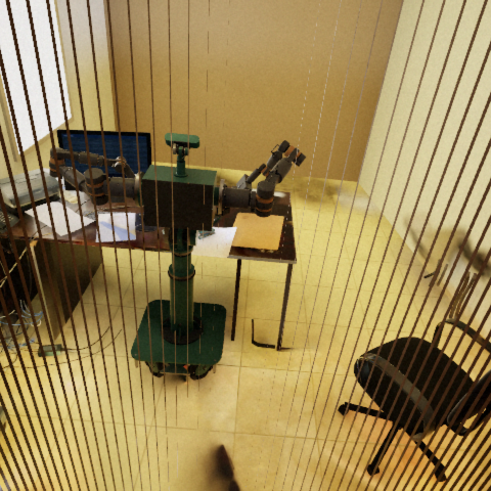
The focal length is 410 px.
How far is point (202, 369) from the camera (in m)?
2.397
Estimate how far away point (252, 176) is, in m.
2.467
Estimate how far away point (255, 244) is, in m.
2.378
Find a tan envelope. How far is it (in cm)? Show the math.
Position in the image: (263, 234)
Edge pixels: (236, 229), (281, 233)
Apparent size = sqrt((281 - 236)^2 + (233 - 229)^2) = 45 px
True size: about 27.2 cm
Distance from the camera = focal length * true size / apparent size = 410 * 27.2 / 45 = 247.8 cm
